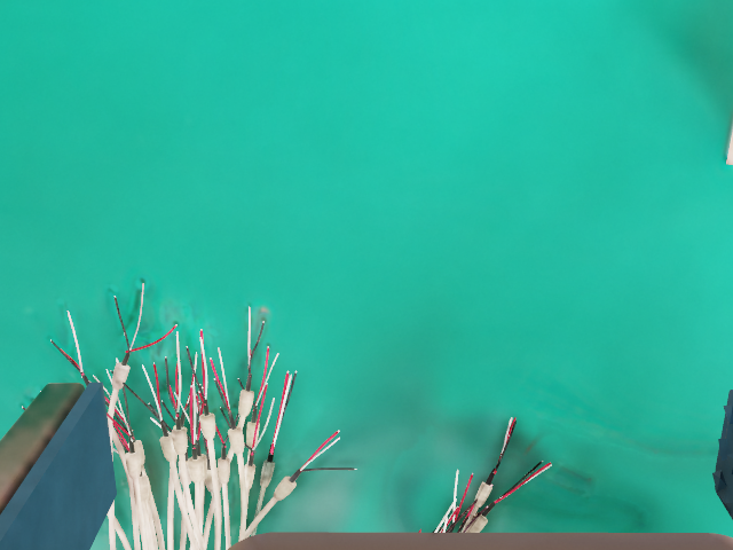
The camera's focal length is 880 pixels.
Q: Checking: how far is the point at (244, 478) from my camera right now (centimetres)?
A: 62.1 centimetres
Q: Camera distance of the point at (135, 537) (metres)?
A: 0.644 metres
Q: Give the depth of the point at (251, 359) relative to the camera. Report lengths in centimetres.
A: 62.9 centimetres
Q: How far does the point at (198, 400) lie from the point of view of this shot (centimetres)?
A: 62.9 centimetres
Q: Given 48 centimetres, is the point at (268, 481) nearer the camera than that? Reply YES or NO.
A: NO
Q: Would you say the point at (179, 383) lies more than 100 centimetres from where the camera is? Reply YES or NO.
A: NO
